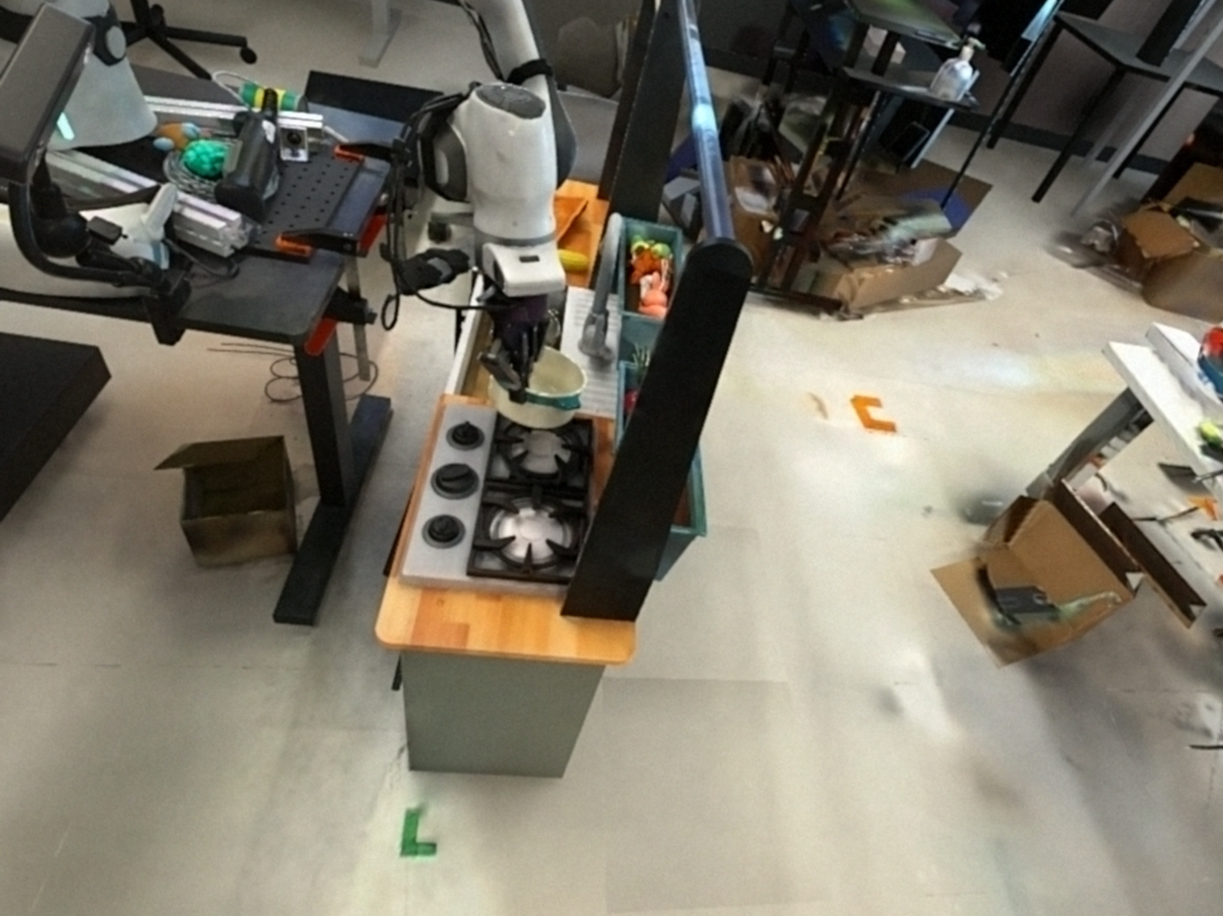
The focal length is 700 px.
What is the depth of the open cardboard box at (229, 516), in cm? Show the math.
Physical size ≈ 23.8 cm
Edge pixels: (218, 441), (236, 561)
Apparent size = √((236 − 218)² + (561 − 441)²) = 121 px
Distance from the camera = focal length × physical size ÷ apparent size = 700 × 23.8 ÷ 121 = 137.7 cm
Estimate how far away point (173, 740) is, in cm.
114.3
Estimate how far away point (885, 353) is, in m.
2.44
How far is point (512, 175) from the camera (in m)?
0.69
